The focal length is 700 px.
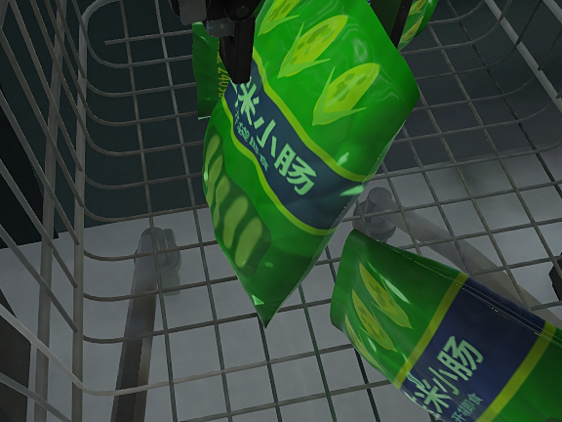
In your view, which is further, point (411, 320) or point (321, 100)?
point (411, 320)

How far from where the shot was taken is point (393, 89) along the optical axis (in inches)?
10.92

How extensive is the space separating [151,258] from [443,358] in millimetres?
396

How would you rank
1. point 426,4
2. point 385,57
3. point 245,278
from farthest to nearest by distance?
point 426,4 → point 245,278 → point 385,57

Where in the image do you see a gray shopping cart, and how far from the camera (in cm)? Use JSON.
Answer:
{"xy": [140, 328], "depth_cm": 53.2}

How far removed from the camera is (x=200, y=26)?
0.411 m

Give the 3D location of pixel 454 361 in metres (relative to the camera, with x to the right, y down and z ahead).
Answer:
(0.077, 0.067, 0.314)

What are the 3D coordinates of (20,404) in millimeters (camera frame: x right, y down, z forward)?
(-269, 201, 717)

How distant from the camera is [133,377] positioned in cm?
48.7

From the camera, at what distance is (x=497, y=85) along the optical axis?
516mm

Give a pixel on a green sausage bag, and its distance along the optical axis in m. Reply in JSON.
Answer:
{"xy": [318, 95], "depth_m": 0.299}

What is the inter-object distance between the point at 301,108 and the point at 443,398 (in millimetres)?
157

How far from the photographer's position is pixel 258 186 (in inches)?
13.65

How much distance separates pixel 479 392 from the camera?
31.5 cm

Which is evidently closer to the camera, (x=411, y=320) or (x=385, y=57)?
(x=385, y=57)

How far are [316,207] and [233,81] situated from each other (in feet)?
0.227

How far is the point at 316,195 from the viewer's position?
31.6 cm

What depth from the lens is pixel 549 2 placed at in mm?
462

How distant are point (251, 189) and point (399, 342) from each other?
105 millimetres
